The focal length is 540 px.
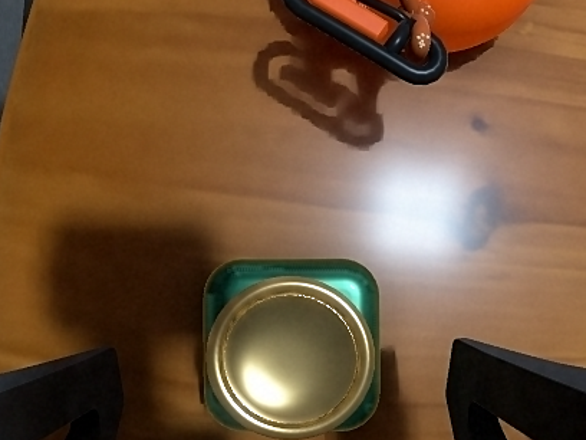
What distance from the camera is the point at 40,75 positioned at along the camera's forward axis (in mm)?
149

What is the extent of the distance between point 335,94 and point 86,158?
0.07m

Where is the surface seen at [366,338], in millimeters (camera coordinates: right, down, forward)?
(14, 22, 99)

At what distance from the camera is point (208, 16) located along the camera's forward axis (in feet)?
0.49

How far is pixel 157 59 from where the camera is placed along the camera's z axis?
0.15 m

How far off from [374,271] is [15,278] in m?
0.10

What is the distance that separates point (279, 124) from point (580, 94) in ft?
0.30

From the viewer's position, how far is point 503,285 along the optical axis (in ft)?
0.46

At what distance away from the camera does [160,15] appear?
0.15m

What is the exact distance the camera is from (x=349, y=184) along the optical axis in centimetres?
14.4

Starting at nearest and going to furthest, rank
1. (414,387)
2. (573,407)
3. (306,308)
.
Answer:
(573,407) → (306,308) → (414,387)

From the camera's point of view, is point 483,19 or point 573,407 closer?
point 573,407

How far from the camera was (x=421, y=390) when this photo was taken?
0.14 meters

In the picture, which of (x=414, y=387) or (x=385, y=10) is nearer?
(x=385, y=10)

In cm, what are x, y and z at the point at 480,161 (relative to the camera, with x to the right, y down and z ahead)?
(5.2, -1.6, 14.4)

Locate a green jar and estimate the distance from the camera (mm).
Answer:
(323,324), 101 mm

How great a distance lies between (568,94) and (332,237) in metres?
0.08

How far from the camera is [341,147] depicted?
145 millimetres
